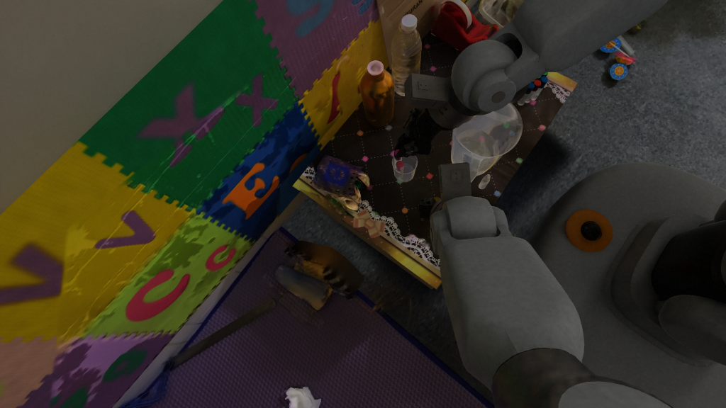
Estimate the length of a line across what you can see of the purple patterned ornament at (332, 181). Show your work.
Actual span ≈ 11.3 cm
Edges: (316, 174), (360, 194)
Span in pixels = √((360 − 316)² + (194 − 174)²) = 48 px
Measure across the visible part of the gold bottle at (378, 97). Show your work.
Actual span ≈ 7.1 cm
Edges: (362, 100), (394, 96)
Span in pixels = √((394 − 362)² + (100 − 96)²) = 32 px
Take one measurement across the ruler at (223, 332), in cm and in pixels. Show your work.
Actual span ≈ 33.0 cm
Edges: (170, 364), (273, 302)
Span in pixels = √((273 − 170)² + (364 − 302)²) = 120 px
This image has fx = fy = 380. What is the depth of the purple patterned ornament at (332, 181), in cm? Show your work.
Distance from the camera = focal length × actual span ÷ span in pixels = 380 × 11.3 ÷ 48 = 89.5 cm
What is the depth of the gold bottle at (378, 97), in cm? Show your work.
Distance from the camera = focal length × actual span ÷ span in pixels = 380 × 7.1 ÷ 32 = 84.3 cm
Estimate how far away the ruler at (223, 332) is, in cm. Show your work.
Distance from the camera = focal length × actual span ÷ span in pixels = 380 × 33.0 ÷ 120 = 104.5 cm
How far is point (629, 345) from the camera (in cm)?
75.9
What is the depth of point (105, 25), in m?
0.447
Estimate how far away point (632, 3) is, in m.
0.443
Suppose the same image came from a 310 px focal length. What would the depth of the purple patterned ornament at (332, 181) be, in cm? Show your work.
Distance from the camera = focal length × actual span ÷ span in pixels = 310 × 11.3 ÷ 48 = 73.0 cm
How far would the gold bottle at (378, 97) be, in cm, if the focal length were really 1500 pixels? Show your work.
Distance from the camera = focal length × actual span ÷ span in pixels = 1500 × 7.1 ÷ 32 = 332.8 cm
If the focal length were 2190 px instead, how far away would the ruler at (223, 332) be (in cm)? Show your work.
Distance from the camera = focal length × actual span ÷ span in pixels = 2190 × 33.0 ÷ 120 = 602.2 cm
